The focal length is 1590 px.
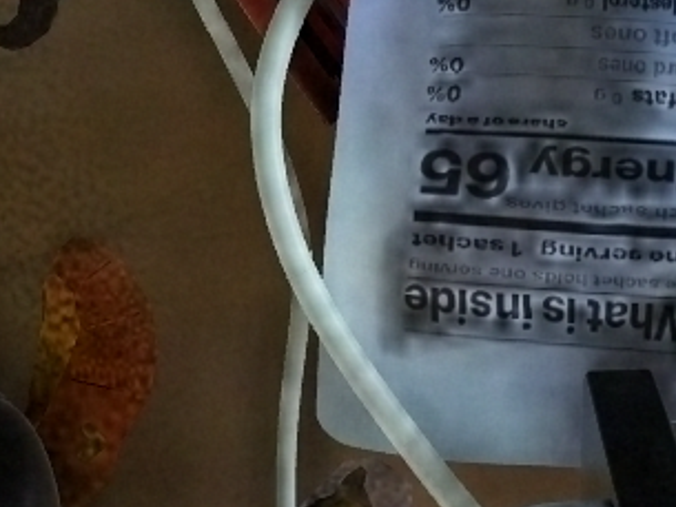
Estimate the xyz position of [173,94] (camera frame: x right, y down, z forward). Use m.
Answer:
(-0.029, -0.029, 0.287)

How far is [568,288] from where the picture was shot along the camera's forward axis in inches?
6.88

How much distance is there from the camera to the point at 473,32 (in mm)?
176

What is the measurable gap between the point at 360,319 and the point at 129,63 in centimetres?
12.2

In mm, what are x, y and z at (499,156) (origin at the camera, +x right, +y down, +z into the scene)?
(18, -11, 175)

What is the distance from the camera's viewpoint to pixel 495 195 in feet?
0.574

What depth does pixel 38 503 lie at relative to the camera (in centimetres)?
26.6

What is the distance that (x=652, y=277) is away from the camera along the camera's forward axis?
172 millimetres

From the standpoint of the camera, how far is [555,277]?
0.175 meters

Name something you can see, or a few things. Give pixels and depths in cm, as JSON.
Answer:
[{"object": "white cable", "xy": [417, 450], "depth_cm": 17.5}]

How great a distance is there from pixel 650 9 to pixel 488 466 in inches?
5.35

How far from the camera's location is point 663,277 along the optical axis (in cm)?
17.2

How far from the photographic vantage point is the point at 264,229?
288 millimetres
